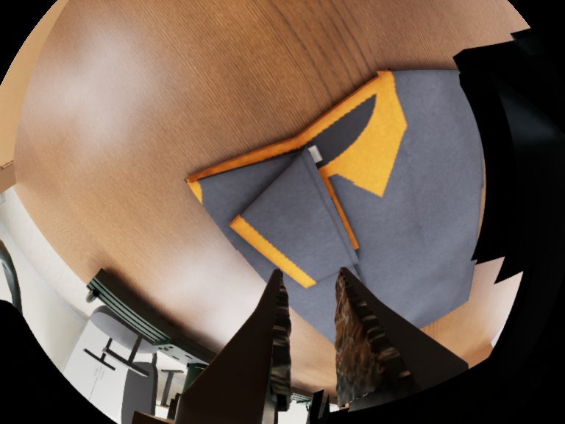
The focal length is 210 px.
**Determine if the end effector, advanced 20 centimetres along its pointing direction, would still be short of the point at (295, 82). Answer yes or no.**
No

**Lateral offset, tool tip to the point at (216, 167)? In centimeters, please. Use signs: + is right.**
-6.3

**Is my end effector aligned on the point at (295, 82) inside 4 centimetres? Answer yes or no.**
No

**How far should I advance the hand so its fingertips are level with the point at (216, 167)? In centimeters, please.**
7.5

